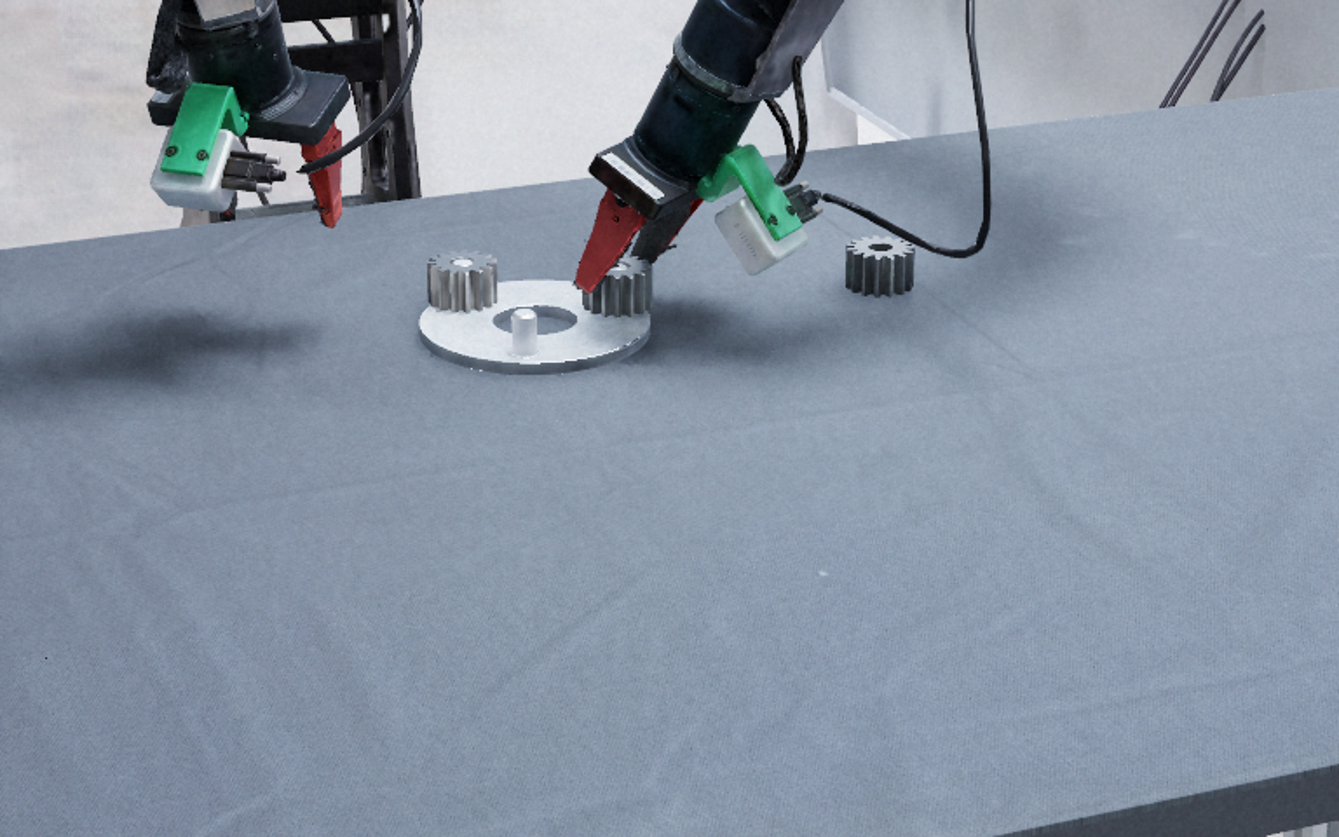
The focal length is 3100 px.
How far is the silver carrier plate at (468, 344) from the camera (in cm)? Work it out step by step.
Physical span: about 13.6 cm
Edges: (420, 327), (650, 327)
Apparent span = 650 - 420 = 230 px
Distance = focal length * physical span / apparent span = 3100 * 13.6 / 230 = 183.3 cm
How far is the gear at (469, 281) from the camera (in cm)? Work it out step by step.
Physical span: about 4.1 cm
Edges: (427, 281), (496, 281)
Apparent span = 496 - 427 = 69 px
Distance = focal length * physical span / apparent span = 3100 * 4.1 / 69 = 184.2 cm
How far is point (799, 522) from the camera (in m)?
1.601
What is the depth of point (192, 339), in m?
1.840
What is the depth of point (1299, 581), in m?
1.537
